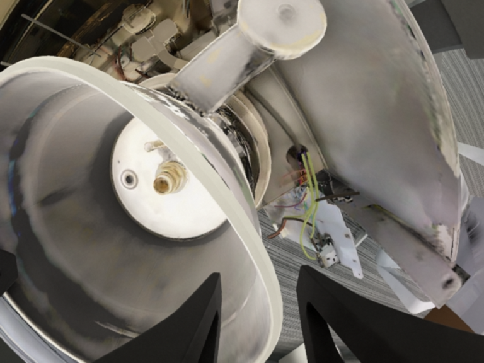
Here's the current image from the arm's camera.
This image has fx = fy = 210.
left/right distance from the fingertips to the yellow-green wire at [312, 203]
Give it in centimetres. Roughly is fine. Answer: right: 7
left/right distance from the fingertips to point [88, 289]
Give it in centimetres. Roughly is fine. Answer: left: 12
left/right distance from the fingertips to point [68, 159]
Give it in centimetres. Roughly is fine. Answer: left: 14
